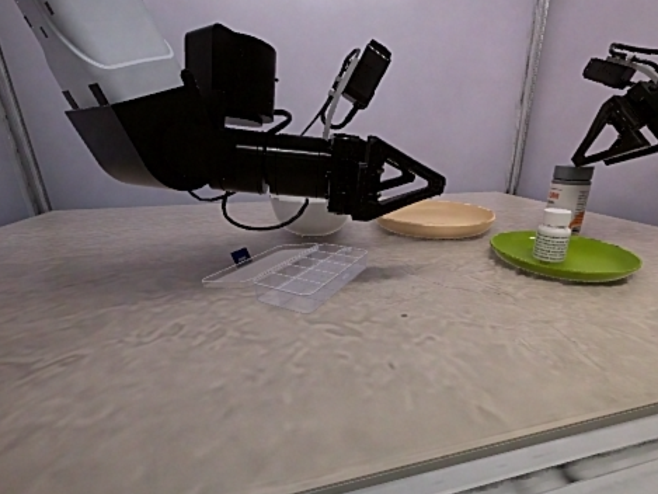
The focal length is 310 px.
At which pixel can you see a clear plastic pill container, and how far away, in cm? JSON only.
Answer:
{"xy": [278, 275], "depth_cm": 30.3}

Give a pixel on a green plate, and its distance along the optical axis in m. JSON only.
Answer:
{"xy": [588, 254], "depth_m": 0.370}

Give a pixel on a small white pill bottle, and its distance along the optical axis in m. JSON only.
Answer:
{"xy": [550, 244], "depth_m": 0.342}

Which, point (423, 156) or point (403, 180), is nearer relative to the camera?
point (403, 180)

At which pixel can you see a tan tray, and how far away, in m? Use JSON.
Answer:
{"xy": [458, 214], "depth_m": 0.581}

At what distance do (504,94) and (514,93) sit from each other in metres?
0.032

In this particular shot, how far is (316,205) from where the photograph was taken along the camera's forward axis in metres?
0.424

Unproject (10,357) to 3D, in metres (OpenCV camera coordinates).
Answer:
(-0.216, 0.075, 0.233)

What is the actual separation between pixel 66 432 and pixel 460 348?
232 millimetres

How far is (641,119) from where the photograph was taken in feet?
1.050

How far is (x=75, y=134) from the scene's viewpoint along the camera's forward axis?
74.3 centimetres

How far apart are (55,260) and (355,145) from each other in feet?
1.323

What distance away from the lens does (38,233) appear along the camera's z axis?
0.546m

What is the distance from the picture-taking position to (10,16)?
664 mm

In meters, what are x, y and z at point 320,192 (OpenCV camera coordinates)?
(-0.005, -0.050, 0.291)

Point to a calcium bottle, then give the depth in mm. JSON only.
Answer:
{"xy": [573, 174], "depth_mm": 417}

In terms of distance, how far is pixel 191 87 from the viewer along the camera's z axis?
8.59 inches

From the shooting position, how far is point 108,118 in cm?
19.4

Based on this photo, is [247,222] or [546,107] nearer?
[247,222]

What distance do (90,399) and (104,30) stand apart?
206 mm

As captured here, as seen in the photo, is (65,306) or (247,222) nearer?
(65,306)

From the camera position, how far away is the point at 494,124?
88.1cm
